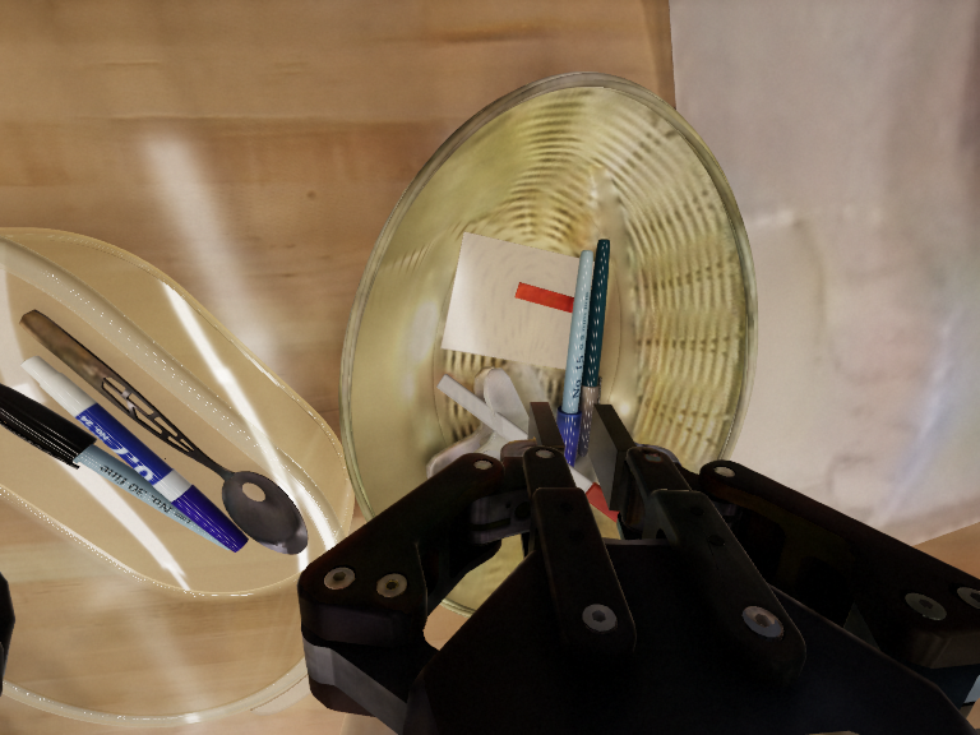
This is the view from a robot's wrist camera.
What is the Euclidean distance from the gripper fingertips to the flat beige square at pixel 530,296, in inches? A rough figure will do.
Around 3 inches.
how far up or down should you move the gripper, in its own frame, to line up on the light blue marker at pixel 116,475, in inches? A rough figure will do.
Down 2 inches.
Tell me the sideways offset of the blue white marker at pixel 181,491 relative to the end effector. (in inches) A rough figure will do.
Left 8 inches.
For the next grasp on the light blue pen at pixel 569,423, shift left or shift right?
Right.
What lateral offset do the fingertips have to make up to be aligned with the dark metal utensil at pixel 289,528, in inches? A rough figure will do.
Left 6 inches.
